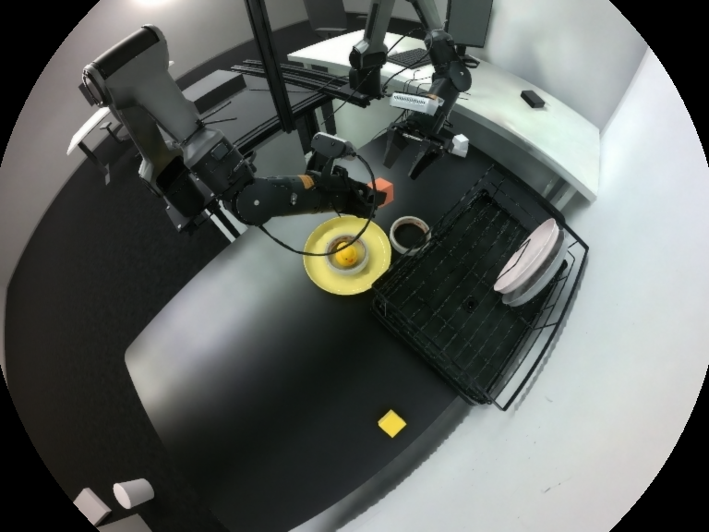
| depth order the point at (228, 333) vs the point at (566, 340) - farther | The point at (228, 333). |
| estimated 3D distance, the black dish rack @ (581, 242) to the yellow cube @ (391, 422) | 537 millimeters. |
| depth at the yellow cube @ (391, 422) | 374 millimeters. |
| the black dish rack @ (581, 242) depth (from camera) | 396 millimeters. |
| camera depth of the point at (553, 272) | 316 millimeters. |
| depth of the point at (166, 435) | 385 millimeters. |
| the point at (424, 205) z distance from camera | 589 millimeters. |
